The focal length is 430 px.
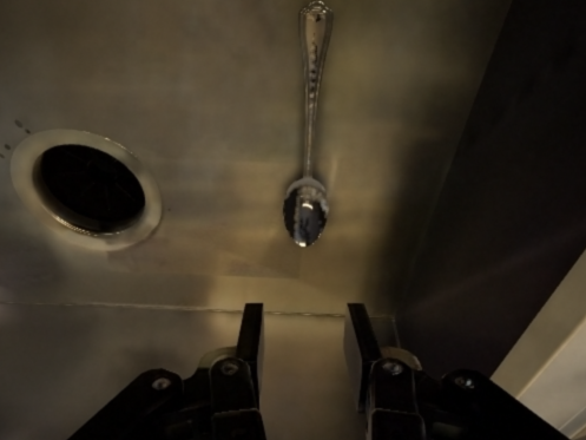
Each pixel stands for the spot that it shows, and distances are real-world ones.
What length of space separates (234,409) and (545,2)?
233mm

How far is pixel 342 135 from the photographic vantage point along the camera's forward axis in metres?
0.303

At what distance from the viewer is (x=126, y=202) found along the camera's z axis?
1.242 ft

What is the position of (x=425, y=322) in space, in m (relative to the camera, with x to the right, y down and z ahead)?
(0.108, 0.084, 0.347)

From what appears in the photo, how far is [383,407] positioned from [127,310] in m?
0.371

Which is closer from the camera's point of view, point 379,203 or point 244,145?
point 244,145

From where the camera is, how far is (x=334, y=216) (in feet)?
1.149

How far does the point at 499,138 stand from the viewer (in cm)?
25.0

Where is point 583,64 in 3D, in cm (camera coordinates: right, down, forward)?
(12.1, -6.4, 18.6)

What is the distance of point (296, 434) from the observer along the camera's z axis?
0.339 metres

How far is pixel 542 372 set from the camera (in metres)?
0.196

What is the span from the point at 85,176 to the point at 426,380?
1.096 feet

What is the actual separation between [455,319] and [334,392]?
0.451ft

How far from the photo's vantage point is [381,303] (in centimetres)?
42.1

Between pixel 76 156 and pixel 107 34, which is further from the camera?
pixel 76 156

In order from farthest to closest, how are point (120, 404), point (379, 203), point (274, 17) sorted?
point (379, 203), point (274, 17), point (120, 404)

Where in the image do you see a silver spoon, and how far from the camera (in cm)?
(315, 17), 25.3 cm

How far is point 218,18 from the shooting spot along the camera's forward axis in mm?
256
